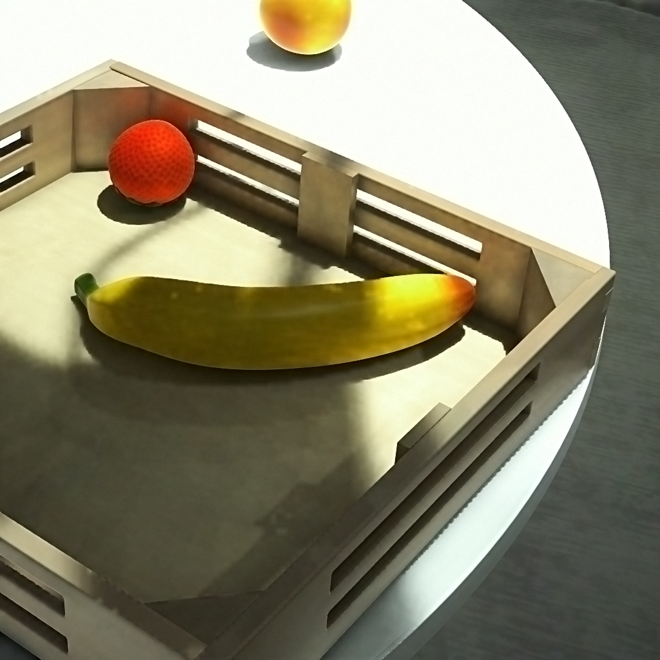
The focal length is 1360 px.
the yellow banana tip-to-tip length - 16 centimeters
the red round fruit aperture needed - 4 centimeters
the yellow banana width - 4 centimeters
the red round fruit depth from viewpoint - 68 centimeters
